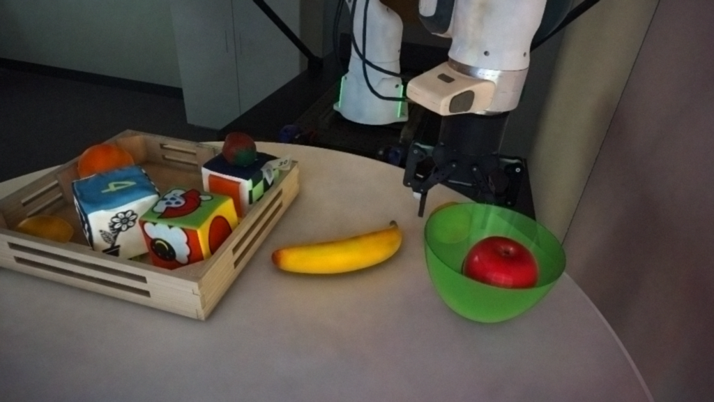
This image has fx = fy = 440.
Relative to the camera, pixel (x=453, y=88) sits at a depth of 17.9 in.
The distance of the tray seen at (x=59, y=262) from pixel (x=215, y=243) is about 6.6 in.
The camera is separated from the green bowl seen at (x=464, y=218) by 21.9 in.
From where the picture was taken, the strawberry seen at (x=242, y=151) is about 22.5 in away.
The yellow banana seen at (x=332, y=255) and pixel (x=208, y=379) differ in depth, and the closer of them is pixel (x=208, y=379).
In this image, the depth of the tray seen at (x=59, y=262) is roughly 19.1 in.
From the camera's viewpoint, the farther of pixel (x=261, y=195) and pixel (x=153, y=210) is pixel (x=261, y=195).
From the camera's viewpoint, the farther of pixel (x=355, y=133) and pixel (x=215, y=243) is pixel (x=355, y=133).
